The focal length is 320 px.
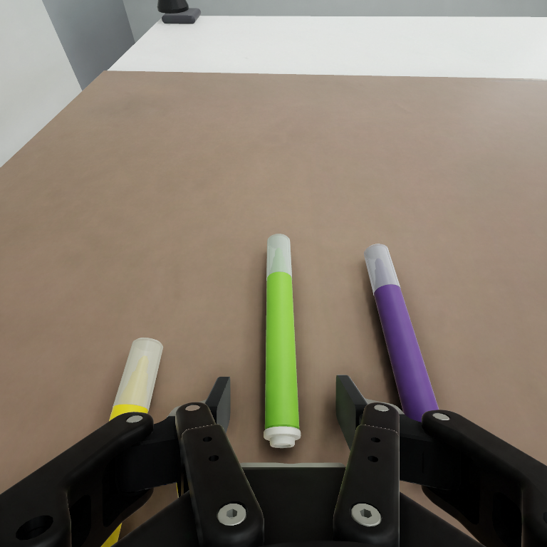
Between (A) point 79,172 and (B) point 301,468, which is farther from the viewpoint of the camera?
(A) point 79,172

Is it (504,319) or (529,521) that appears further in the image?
(504,319)

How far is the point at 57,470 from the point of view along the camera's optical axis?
0.08 m

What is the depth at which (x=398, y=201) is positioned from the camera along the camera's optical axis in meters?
0.26

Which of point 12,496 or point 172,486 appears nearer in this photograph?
point 12,496

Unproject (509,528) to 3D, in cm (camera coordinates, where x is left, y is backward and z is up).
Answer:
(-6.3, -8.3, -6.8)

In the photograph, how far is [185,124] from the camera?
1.143ft

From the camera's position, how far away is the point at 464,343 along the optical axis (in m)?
0.18

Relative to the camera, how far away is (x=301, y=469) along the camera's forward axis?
3.26 inches

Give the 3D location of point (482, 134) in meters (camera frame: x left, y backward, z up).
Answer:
(-0.219, -0.330, 0.145)

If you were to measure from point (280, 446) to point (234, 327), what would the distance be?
70 millimetres

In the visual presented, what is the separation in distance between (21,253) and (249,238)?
0.17m

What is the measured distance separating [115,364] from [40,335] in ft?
0.17

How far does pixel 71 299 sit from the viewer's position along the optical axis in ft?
0.67

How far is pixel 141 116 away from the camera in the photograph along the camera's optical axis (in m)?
0.36

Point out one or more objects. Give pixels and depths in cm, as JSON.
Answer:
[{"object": "green pen", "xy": [281, 295], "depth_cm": 18.4}, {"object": "purple pen", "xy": [414, 380], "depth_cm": 15.2}]

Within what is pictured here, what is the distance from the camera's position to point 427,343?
182mm

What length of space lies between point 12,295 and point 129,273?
0.07 m
